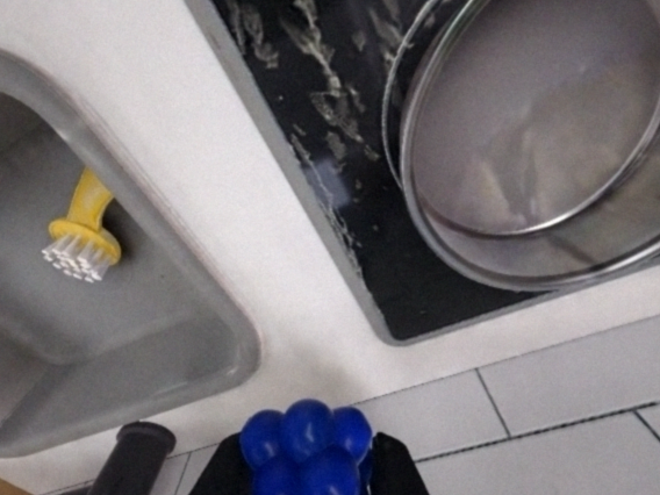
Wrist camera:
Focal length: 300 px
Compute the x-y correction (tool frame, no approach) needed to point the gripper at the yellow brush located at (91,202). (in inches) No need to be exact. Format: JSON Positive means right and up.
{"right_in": -5, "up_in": 3}
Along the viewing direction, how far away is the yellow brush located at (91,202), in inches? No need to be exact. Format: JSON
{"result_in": 7}
